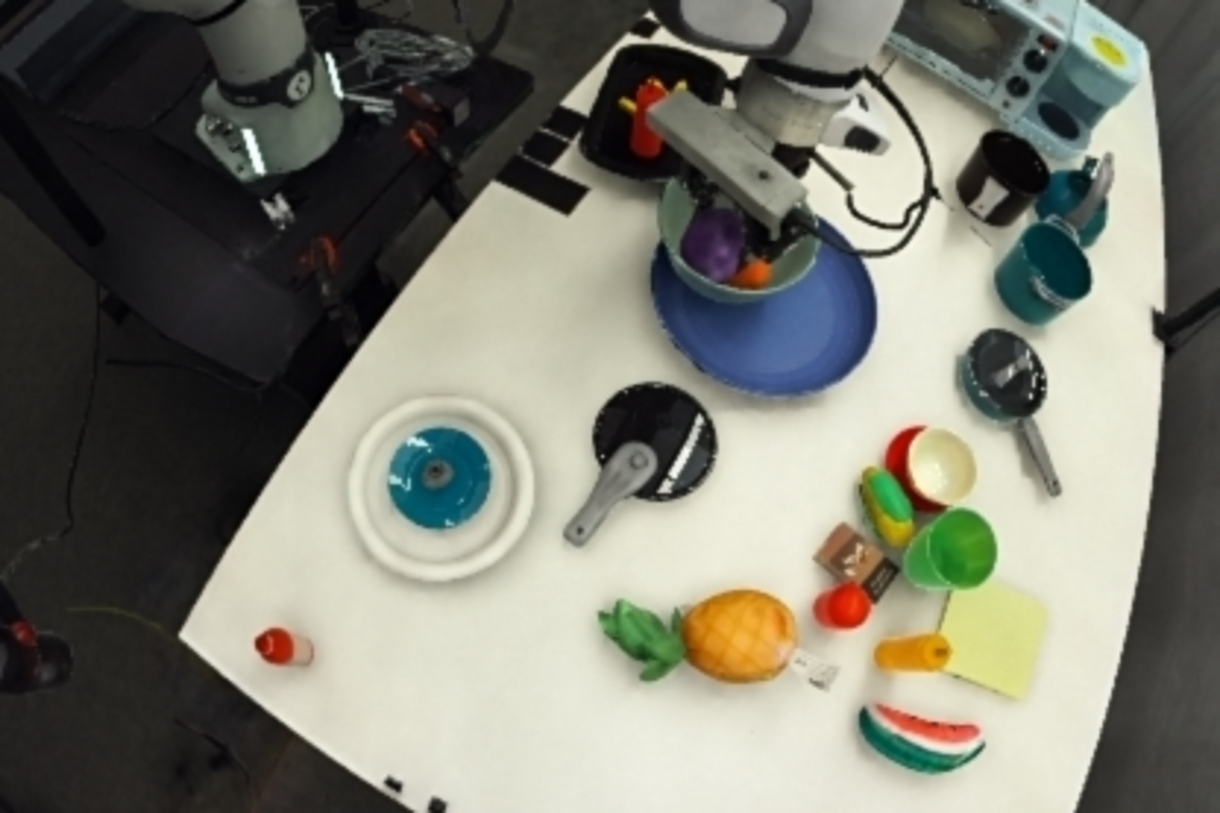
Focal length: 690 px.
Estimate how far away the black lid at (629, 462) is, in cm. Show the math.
Real size: about 10.1 cm
Opposite edges: (603, 408), (649, 501)
Size in the image = sqrt((649 - 603)^2 + (501 - 408)^2) = 104 px
Depth = focal length * real size / size in the image = 690 * 10.1 / 104 = 67.0 cm
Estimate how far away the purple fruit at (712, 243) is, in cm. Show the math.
Real size: about 7.1 cm
Opposite edges: (712, 208), (712, 281)
Size in the image = 281 - 208 = 73 px
Depth = focal length * real size / size in the image = 690 * 7.1 / 73 = 67.1 cm
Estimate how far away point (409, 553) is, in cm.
58.2
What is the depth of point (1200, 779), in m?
0.585
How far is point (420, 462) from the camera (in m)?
0.618
